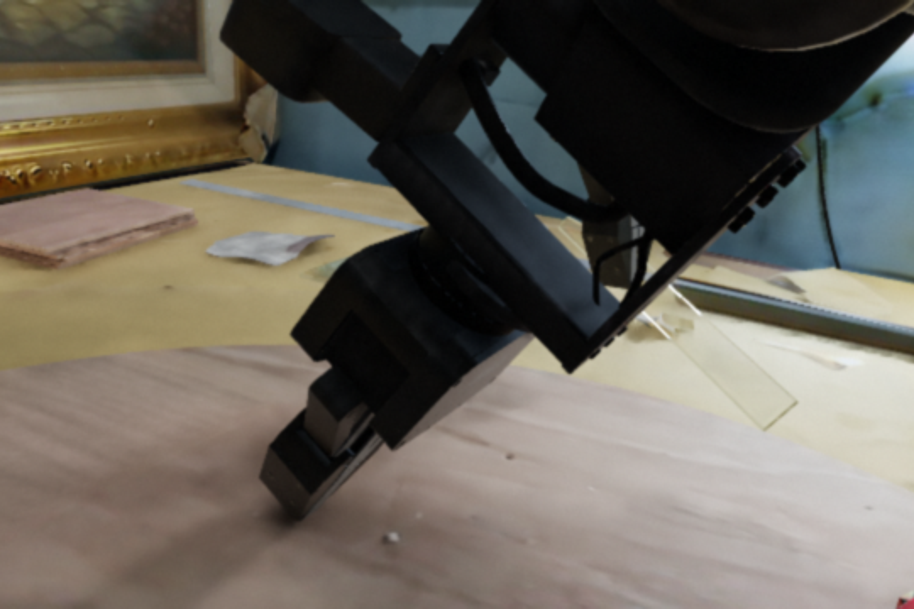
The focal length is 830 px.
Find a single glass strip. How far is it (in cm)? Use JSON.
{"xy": [671, 320], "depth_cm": 51.0}
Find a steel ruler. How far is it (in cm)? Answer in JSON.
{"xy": [363, 217], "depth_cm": 88.5}
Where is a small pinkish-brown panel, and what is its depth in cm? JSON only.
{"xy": [41, 227], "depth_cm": 67.7}
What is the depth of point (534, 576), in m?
0.330
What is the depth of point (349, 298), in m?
0.265
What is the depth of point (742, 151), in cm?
20.9
